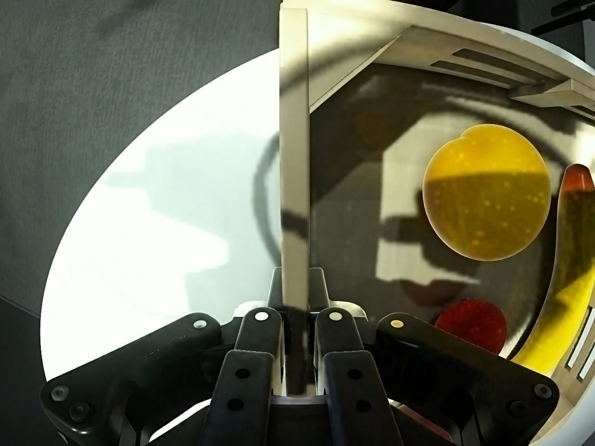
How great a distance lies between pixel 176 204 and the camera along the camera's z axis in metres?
0.154

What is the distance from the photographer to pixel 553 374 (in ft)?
0.616

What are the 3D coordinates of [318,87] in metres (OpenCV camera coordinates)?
(0.006, -0.039, 0.078)

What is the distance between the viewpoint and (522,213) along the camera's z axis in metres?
0.083

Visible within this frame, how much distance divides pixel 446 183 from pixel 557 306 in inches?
5.75

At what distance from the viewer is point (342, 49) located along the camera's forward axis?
7.5cm

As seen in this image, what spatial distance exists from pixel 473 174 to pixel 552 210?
11.8cm

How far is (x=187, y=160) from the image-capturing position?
0.148m

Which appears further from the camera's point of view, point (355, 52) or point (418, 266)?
point (418, 266)

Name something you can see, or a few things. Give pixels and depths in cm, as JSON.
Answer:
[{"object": "yellow round fruit", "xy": [488, 180], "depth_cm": 8.7}]

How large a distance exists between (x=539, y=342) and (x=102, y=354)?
1.114ft

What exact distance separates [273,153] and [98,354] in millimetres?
216

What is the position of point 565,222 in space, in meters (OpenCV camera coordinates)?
(0.166, 0.000, 0.126)

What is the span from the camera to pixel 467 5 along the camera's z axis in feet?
2.326

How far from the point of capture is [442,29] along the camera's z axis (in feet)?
0.239

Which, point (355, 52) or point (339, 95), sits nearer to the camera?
point (355, 52)

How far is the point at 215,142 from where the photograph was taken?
14.6 cm

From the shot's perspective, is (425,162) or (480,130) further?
(425,162)
